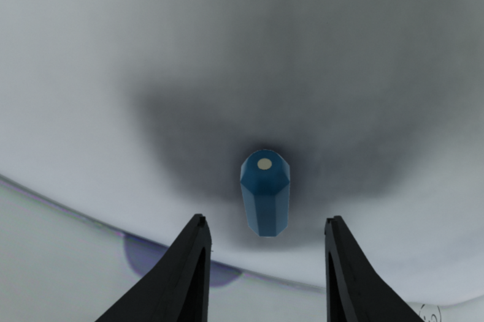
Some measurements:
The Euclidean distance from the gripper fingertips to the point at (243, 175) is 2.3 cm.
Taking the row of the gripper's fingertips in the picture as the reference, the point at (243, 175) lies above it.
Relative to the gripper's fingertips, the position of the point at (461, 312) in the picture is lower.
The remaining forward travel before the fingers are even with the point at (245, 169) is 0.8 cm.
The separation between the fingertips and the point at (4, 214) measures 16.1 cm.
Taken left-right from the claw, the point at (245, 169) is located 0.7 cm to the left.
